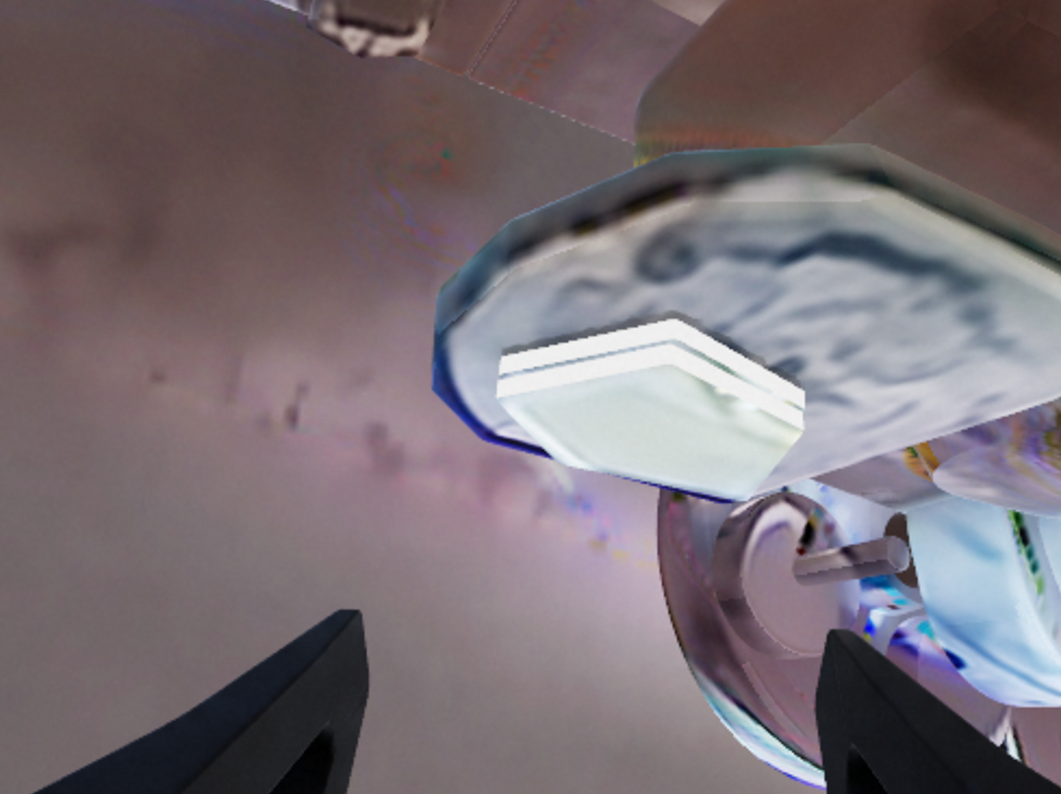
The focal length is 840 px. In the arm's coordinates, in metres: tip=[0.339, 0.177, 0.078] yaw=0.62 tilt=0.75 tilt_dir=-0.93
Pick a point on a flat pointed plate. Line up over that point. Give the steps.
Flat pointed plate: at (938, 302)
Where the gripper would land: (594, 412)
Gap right in the image ≈ 0.042 m
Gap up in the image ≈ 0.026 m
Image right, in the arm's axes = (cos(yaw), sin(yaw)) = (cos(0.62), sin(0.62)) = (0.814, 0.581)
Image up, in the arm's axes = (-sin(yaw), cos(yaw)) = (-0.581, 0.814)
Move = gap right · image right + gap up · image up = 0.042 · (0.814, 0.581) + 0.026 · (-0.581, 0.814) = (0.019, 0.046) m
Goal = tip + move = (0.339, 0.177) + (0.019, 0.046) = (0.358, 0.223) m
Distance to move = √(0.019² + 0.046²) = 0.050 m
Lined up already (within 0.02 m)? 0.050 ≥ 0.02, so no
